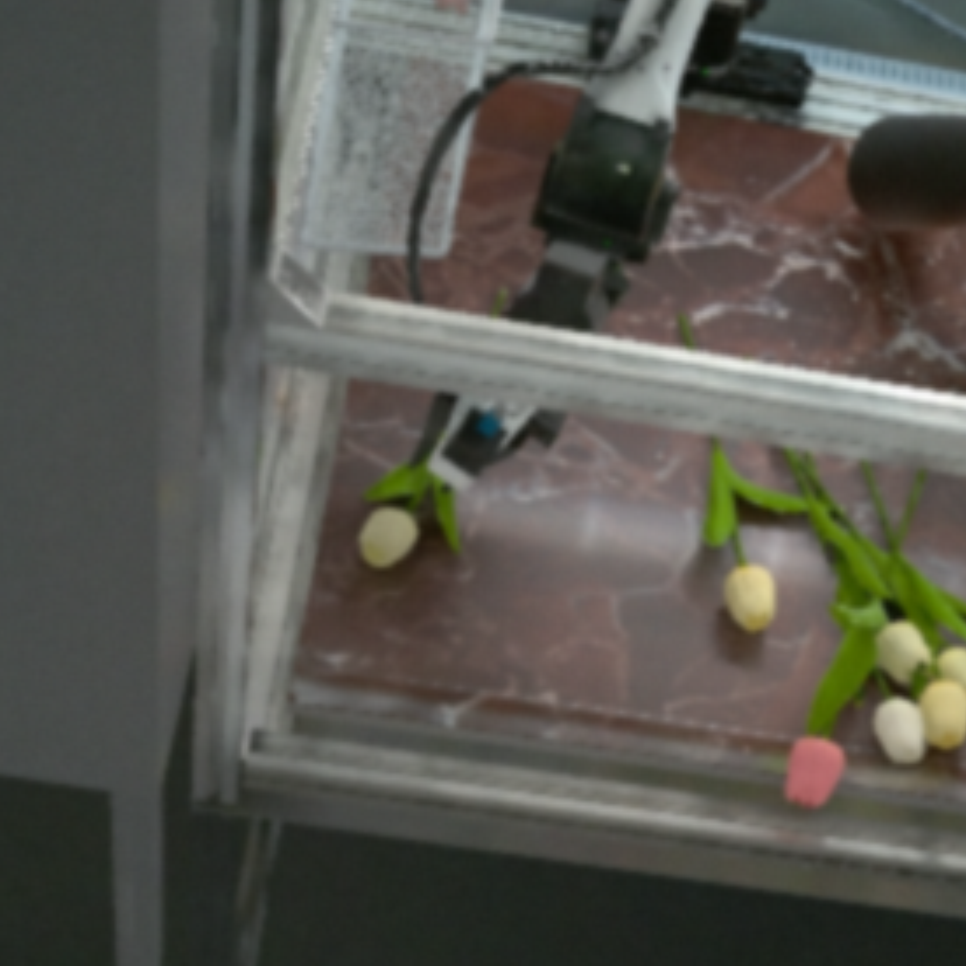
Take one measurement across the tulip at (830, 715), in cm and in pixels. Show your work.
Physical size ~ 14.1 cm
Opposite edges: (806, 808), (859, 609)
Size in the image = sqrt((859 - 806)**2 + (808 - 609)**2) = 206 px
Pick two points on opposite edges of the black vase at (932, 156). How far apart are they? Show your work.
Physical size ~ 9.3 cm
Opposite edges: (932, 112), (932, 231)
Size in the image = 231 - 112 = 119 px
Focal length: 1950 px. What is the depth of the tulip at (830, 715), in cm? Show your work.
Distance from the camera = focal length * physical size / size in the image = 1950 * 14.1 / 206 = 133.5 cm
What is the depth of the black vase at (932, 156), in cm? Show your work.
Distance from the camera = focal length * physical size / size in the image = 1950 * 9.3 / 119 = 152.4 cm
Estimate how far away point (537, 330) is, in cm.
100.3
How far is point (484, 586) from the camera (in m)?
1.396
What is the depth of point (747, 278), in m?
1.636
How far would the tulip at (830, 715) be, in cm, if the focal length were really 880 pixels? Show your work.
Distance from the camera = focal length * physical size / size in the image = 880 * 14.1 / 206 = 60.2 cm
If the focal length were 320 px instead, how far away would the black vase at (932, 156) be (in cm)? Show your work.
Distance from the camera = focal length * physical size / size in the image = 320 * 9.3 / 119 = 25.0 cm
